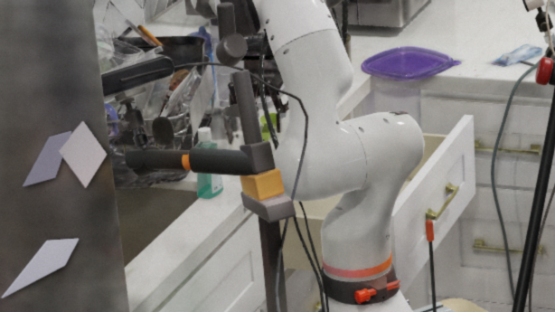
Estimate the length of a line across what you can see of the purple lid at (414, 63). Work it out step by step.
True size: about 21.0 cm
Endpoints: (361, 63), (460, 63)
Size in the image = 460 - 361 = 99 px
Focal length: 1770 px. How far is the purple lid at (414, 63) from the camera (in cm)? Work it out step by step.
Depth = focal length * true size / size in the image = 1770 * 21.0 / 99 = 375.5 cm
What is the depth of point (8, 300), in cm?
204.8
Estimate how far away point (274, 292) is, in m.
2.48
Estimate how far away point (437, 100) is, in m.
3.73
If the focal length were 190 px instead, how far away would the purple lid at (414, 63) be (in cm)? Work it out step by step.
Depth = focal length * true size / size in the image = 190 * 21.0 / 99 = 40.3 cm
